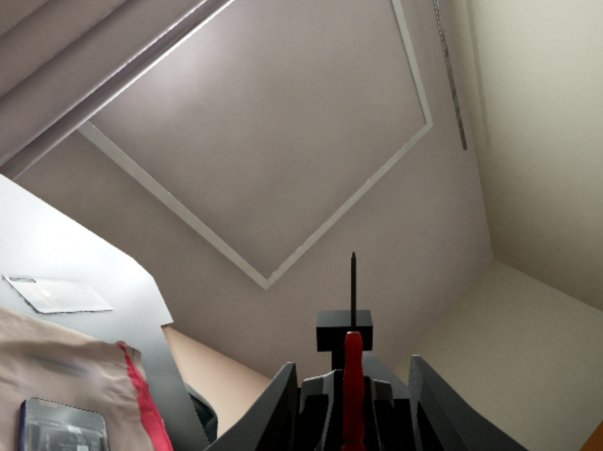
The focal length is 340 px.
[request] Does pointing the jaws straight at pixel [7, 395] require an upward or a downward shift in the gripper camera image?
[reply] Down.
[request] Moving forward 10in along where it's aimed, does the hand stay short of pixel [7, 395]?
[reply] Nope.
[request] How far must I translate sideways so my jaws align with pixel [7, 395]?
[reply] 11.5in left.
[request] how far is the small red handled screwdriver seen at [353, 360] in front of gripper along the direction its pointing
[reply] 0.5in.
